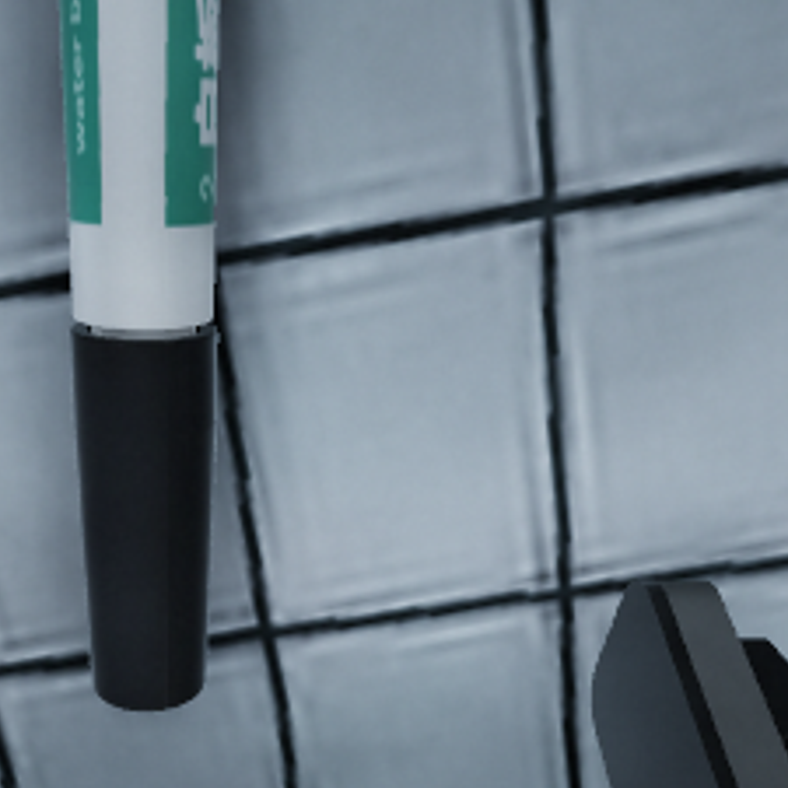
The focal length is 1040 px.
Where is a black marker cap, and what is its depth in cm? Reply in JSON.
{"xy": [134, 513], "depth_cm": 11.0}
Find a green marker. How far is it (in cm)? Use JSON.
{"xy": [166, 15], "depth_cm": 9.4}
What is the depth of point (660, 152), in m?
0.113
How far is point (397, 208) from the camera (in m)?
0.115
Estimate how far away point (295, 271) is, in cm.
11.7
